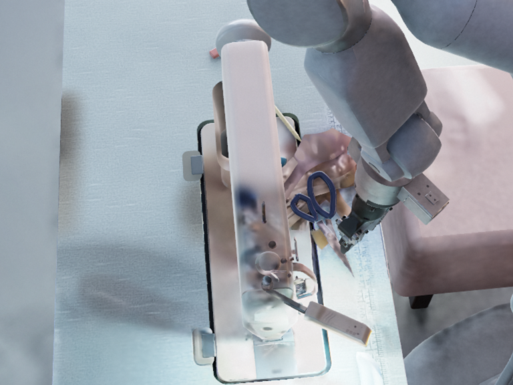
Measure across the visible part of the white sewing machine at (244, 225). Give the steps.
Real span ~ 55.9 cm
Edges: (221, 27), (262, 380)
Span in pixels = sqrt((262 - 221)**2 + (380 - 27)**2) = 355 px
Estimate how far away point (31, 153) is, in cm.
226.5
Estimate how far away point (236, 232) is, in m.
1.131
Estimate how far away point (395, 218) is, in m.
1.737
